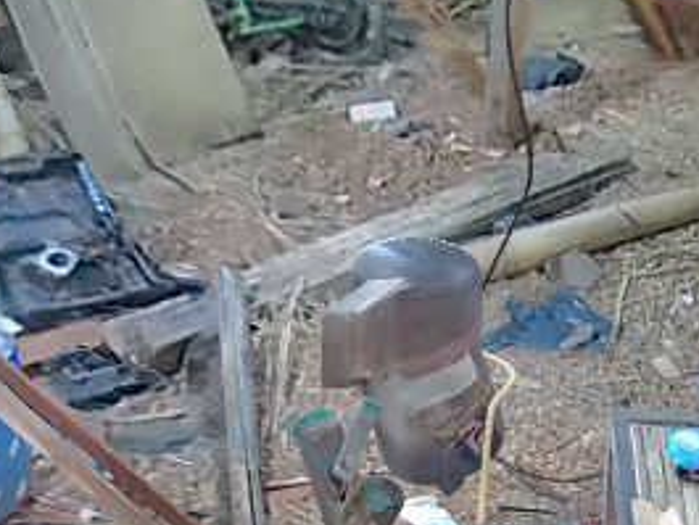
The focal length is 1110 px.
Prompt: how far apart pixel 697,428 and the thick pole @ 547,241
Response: Somewhere around 0.95 m.

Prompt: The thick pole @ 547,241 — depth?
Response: Estimated at 2.23 m.

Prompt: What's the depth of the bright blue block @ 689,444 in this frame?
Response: Estimated at 1.29 m.

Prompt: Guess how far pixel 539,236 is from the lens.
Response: I'd say 2.23 m.

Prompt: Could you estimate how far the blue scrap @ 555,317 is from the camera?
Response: Roughly 2.11 m.

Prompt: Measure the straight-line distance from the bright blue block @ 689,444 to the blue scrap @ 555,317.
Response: Around 0.83 m.

